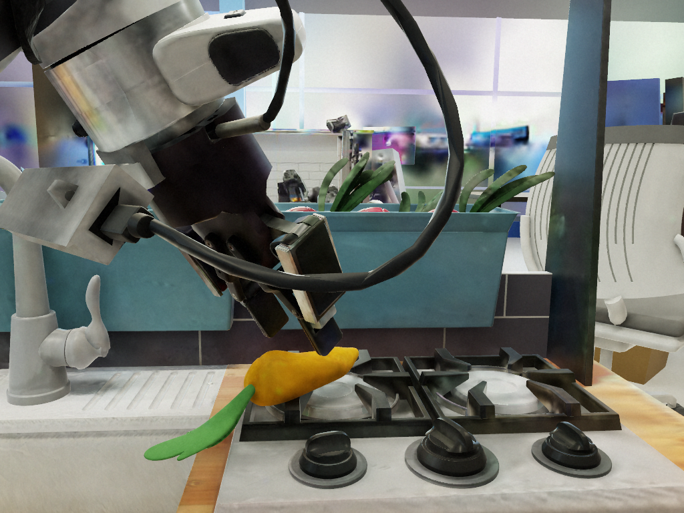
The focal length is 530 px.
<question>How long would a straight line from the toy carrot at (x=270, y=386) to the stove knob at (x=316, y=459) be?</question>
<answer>2.5 in</answer>
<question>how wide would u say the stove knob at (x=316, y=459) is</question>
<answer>1.4 in</answer>
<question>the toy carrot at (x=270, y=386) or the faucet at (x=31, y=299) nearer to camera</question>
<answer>the toy carrot</answer>
